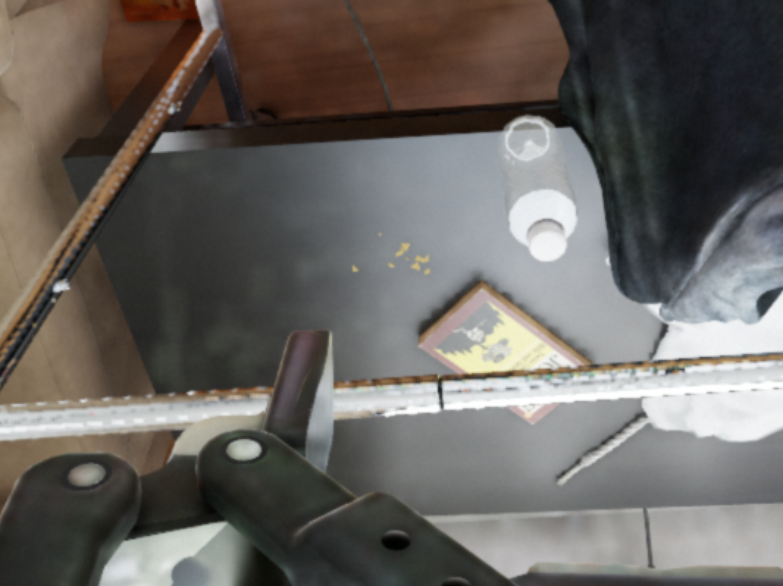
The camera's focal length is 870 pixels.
[INFO] gripper advance to level with point [454, 379]: 11 inches
[INFO] axial distance tip to point [547, 381]: 11 inches
[INFO] axial distance tip to point [41, 413]: 12 inches
[INFO] left/right shift for point [41, 413]: 10 inches to the left
[INFO] Image vertical correction to aim the fingers at point [547, 381]: down
[INFO] Fingers up or down in cam image for point [41, 413]: down
